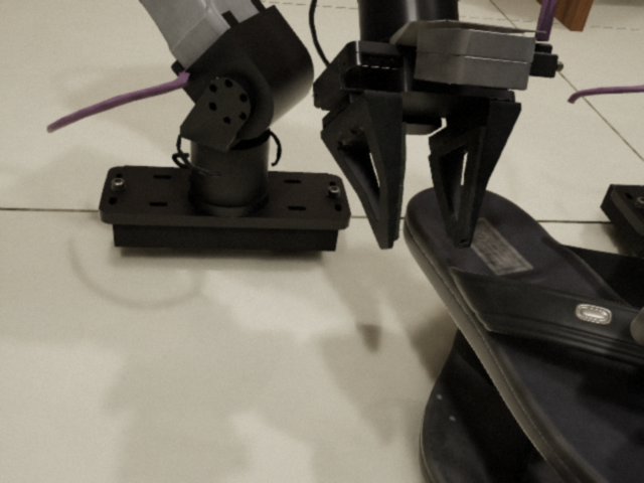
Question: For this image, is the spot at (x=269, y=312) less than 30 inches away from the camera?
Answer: yes

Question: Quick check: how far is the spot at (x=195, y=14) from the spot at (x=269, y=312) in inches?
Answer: 8.8 inches

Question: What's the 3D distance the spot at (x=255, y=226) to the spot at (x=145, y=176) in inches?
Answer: 4.2 inches

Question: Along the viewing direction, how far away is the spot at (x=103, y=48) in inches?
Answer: 34.4 inches

